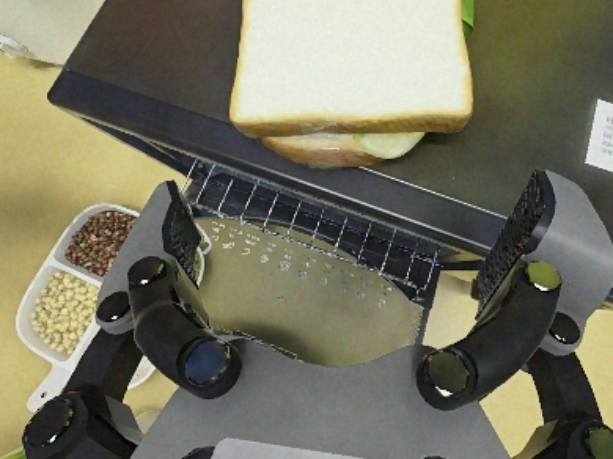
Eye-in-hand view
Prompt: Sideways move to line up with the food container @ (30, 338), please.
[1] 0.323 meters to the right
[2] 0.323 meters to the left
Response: 2

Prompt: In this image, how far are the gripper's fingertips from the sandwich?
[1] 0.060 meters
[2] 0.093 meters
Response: 1

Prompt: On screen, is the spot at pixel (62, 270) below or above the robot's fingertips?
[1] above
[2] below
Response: 2

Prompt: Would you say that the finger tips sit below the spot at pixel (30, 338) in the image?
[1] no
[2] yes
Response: 1

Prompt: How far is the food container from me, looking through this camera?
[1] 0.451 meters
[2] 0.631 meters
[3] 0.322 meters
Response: 3

